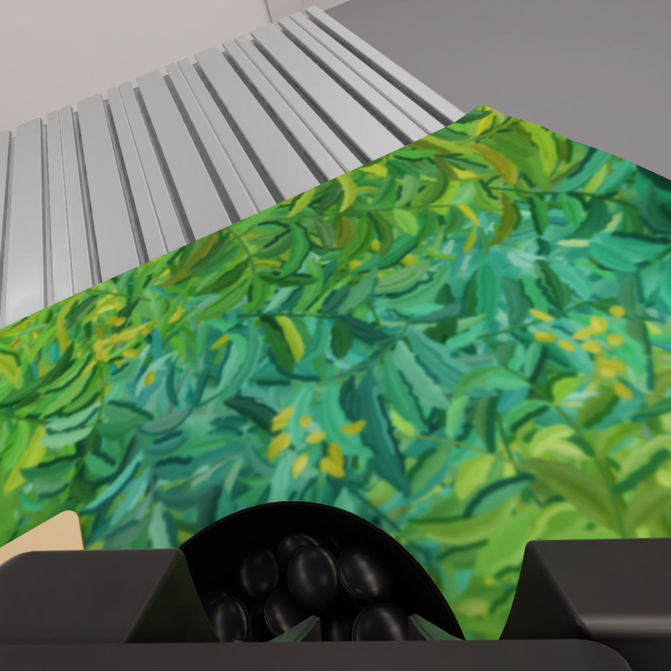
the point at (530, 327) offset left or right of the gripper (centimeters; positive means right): +10
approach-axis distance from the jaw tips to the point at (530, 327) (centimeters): 14
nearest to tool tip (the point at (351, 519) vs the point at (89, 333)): point at (351, 519)
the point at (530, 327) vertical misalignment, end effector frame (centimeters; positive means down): -6
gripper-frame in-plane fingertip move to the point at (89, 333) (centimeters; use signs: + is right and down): [-19, -4]
